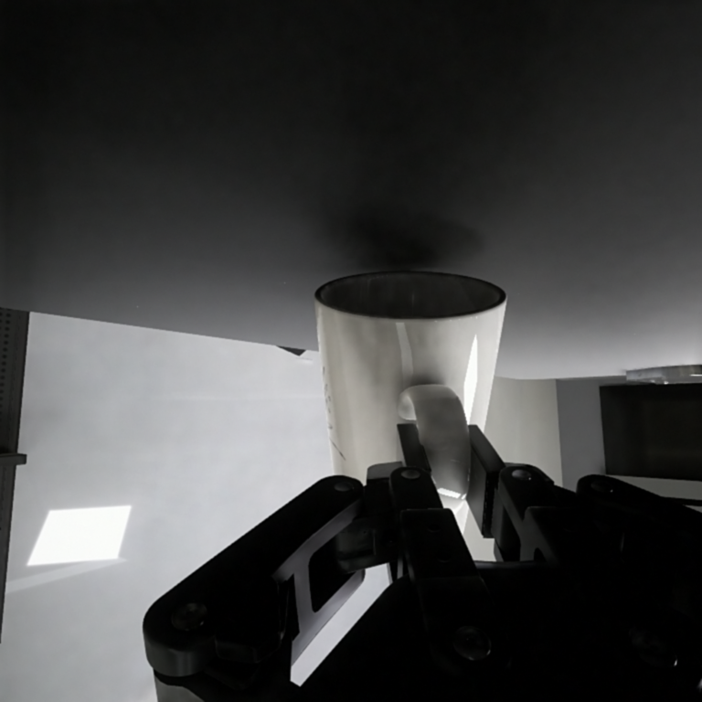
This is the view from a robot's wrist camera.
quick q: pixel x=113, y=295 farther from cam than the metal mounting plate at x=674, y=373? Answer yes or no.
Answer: No
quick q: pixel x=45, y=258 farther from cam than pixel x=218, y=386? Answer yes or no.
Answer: No
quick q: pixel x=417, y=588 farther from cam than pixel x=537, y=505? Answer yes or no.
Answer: No
